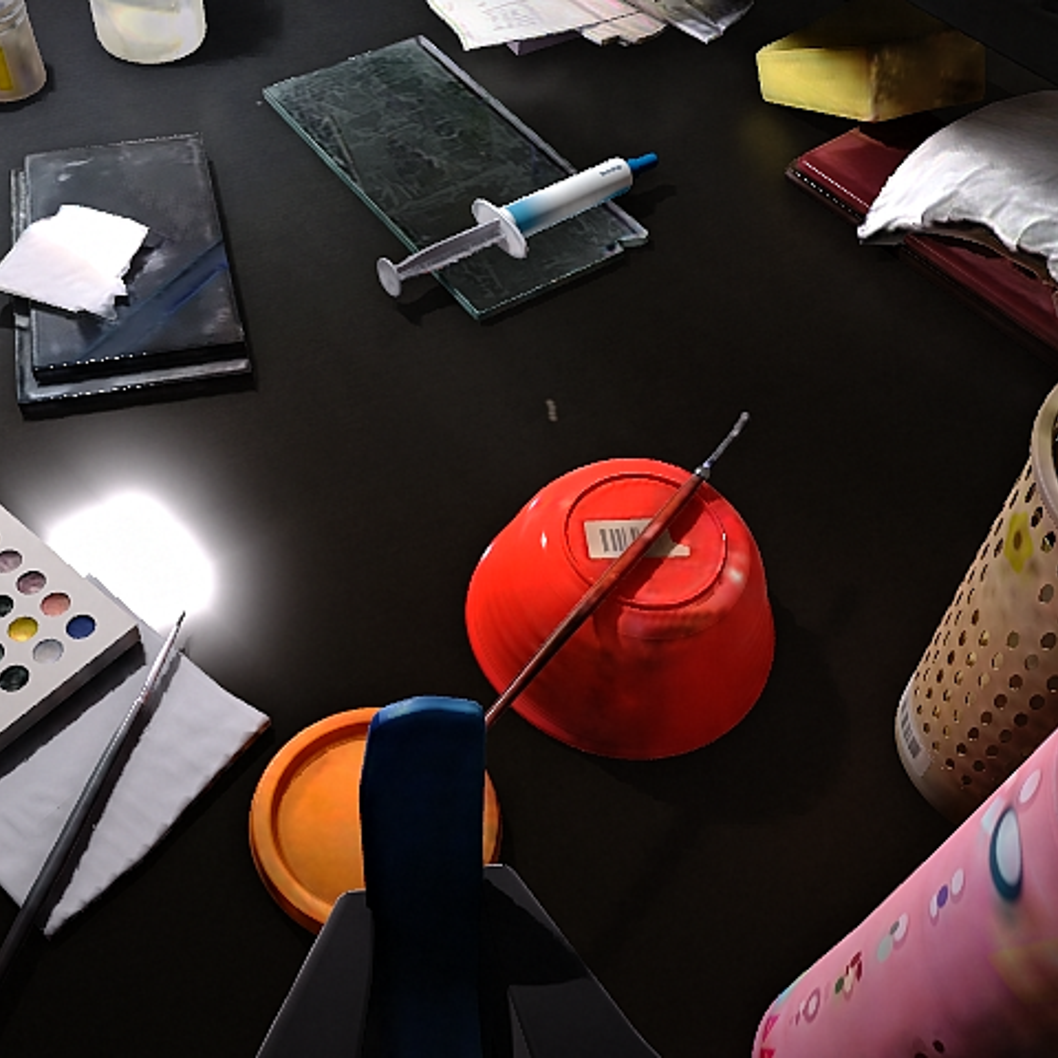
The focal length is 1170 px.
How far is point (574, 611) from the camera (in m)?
0.367
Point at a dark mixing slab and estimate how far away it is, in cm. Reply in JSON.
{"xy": [173, 272], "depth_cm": 51.6}
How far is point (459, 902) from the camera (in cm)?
10.2
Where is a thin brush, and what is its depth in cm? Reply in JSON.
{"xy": [583, 605], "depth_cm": 36.9}
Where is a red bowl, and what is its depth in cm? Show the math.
Position in the image: (653, 627)
Opposite edges: (590, 753), (760, 557)
Size in the image = sqrt((760 - 590)**2 + (753 - 557)**2) = 259 px
Actual size ~ 8.8 cm
Depth = focal length * actual size / size in the image = 1170 * 8.8 / 259 = 39.8 cm
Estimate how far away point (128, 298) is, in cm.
50.5
